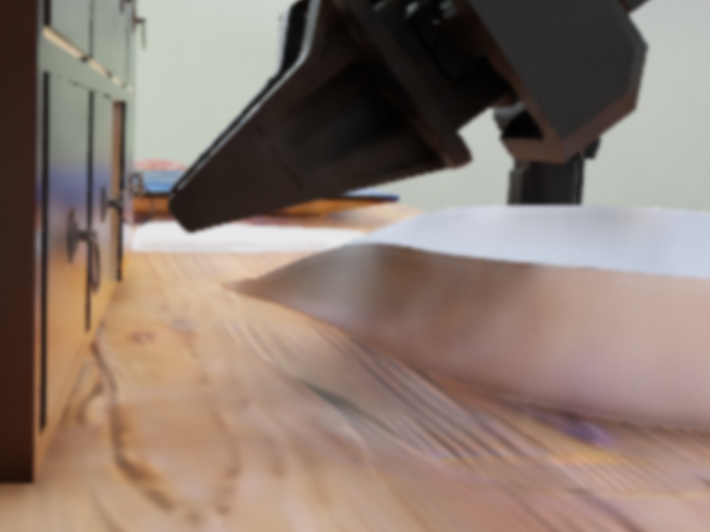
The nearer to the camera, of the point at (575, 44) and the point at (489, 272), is the point at (575, 44).
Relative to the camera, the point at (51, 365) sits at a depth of 8.1 inches.
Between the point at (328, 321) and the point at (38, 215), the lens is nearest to the point at (38, 215).
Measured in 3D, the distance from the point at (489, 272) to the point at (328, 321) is 4.0 inches.
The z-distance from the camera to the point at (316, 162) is 8.6 inches.
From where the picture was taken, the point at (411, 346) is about 12.3 inches away.
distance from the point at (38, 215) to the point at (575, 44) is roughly 4.7 inches
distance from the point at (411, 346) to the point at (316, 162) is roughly 4.5 inches
